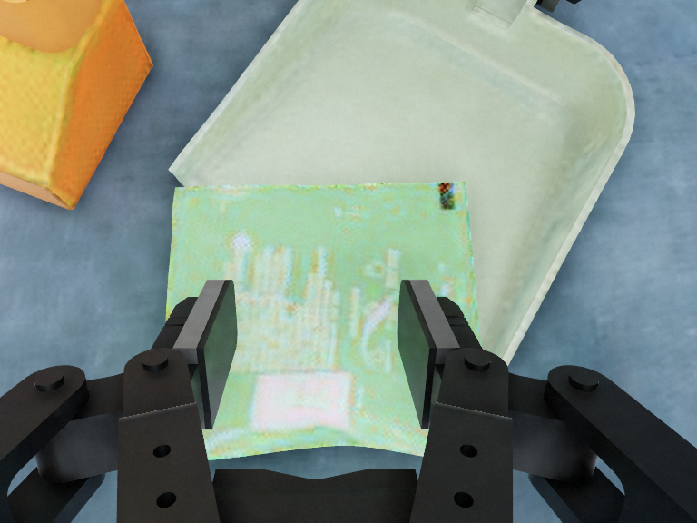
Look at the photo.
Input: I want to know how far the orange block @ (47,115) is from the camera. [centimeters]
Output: 14.8 cm
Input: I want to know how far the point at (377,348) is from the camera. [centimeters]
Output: 15.7 cm
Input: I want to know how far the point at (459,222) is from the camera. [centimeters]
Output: 17.2 cm
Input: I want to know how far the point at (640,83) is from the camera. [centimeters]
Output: 20.2 cm
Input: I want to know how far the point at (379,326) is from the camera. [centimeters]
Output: 15.9 cm
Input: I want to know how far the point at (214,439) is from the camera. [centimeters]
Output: 14.5 cm
